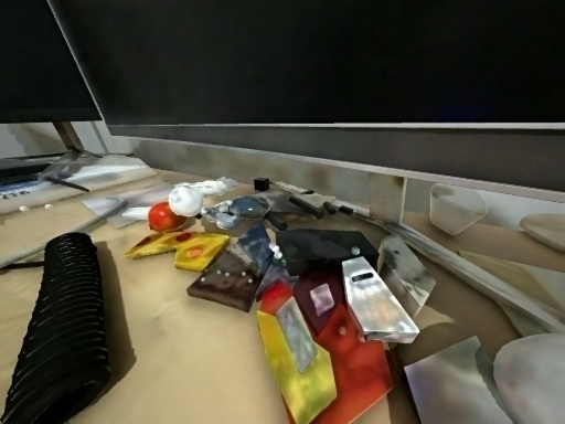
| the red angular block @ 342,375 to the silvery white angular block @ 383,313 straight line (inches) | 1.4 |
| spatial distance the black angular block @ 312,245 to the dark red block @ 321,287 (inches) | 1.2 |
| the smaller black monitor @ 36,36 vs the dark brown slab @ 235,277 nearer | dark brown slab |
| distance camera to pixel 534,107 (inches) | 1.4 |
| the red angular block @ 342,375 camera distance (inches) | 3.0 |
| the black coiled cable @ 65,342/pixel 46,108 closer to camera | black coiled cable @ 65,342 |
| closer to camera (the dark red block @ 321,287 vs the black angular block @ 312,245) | dark red block |
